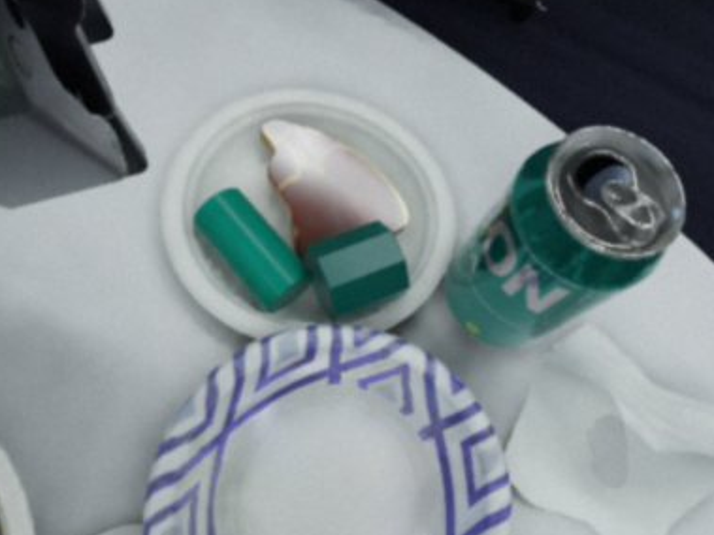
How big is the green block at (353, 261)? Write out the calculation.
Real size ≈ 3.9 cm
Edge pixels: (342, 233), (372, 308)
Apparent size = √((372 - 342)² + (308 - 233)²) = 81 px
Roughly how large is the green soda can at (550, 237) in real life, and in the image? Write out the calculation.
Real size ≈ 11.9 cm
Edge pixels: (446, 297), (674, 167)
Apparent size = √((674 - 446)² + (297 - 167)²) = 262 px
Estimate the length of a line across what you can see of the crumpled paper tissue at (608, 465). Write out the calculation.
Real size ≈ 8.0 cm
Edge pixels: (572, 517), (663, 388)
Apparent size = √((663 - 572)² + (517 - 388)²) = 158 px
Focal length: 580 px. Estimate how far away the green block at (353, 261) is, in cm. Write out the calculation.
Depth = focal length × real size / apparent size = 580 × 3.9 / 81 = 27.9 cm
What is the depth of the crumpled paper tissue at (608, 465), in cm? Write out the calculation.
Depth = focal length × real size / apparent size = 580 × 8.0 / 158 = 29.4 cm
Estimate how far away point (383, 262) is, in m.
0.28
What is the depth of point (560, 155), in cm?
21.9
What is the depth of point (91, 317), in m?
0.28
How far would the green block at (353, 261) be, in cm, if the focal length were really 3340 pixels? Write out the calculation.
Depth = focal length × real size / apparent size = 3340 × 3.9 / 81 = 160.8 cm
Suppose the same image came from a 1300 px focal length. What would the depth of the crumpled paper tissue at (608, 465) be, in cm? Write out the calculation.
Depth = focal length × real size / apparent size = 1300 × 8.0 / 158 = 65.8 cm
